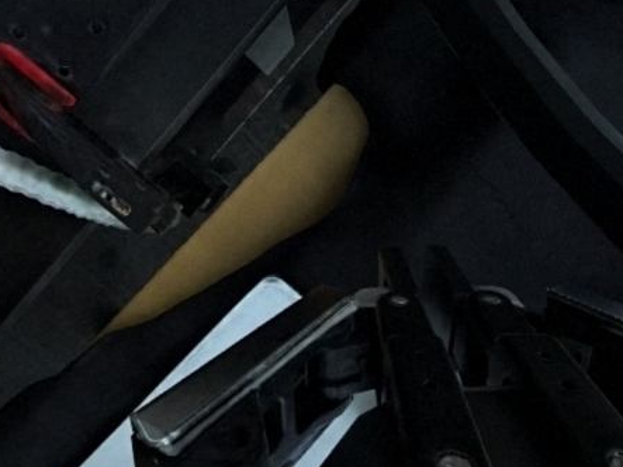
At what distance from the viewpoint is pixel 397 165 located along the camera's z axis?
23.6 cm

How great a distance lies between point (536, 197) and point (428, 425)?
6.63 inches

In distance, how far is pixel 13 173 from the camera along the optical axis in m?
0.22

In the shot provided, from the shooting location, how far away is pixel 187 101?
24.8 centimetres

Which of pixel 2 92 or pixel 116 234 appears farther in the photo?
pixel 116 234

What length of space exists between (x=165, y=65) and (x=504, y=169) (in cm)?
16.7

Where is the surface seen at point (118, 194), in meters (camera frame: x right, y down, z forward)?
(-0.081, -0.016, 0.209)

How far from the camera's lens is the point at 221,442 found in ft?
0.28

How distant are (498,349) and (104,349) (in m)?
0.22

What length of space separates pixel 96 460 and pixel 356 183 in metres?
0.20

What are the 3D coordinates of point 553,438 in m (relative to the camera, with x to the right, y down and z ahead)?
(0.040, 0.034, 0.080)

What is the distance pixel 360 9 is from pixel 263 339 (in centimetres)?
30.5

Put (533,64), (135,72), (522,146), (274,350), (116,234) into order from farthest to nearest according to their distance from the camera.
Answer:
1. (116,234)
2. (135,72)
3. (522,146)
4. (274,350)
5. (533,64)

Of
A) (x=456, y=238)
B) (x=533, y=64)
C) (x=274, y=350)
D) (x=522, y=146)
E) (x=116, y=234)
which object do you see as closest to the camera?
(x=533, y=64)

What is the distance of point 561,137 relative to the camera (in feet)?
0.11

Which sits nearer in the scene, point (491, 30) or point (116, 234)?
point (491, 30)

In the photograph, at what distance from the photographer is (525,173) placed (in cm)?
21.1

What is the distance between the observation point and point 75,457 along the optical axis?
10.74 inches

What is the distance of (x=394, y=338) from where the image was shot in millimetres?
102

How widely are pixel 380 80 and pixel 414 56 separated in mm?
19

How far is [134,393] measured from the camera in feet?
0.87

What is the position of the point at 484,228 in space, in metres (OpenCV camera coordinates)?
(0.079, -0.002, 0.224)

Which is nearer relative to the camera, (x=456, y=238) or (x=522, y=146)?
(x=522, y=146)
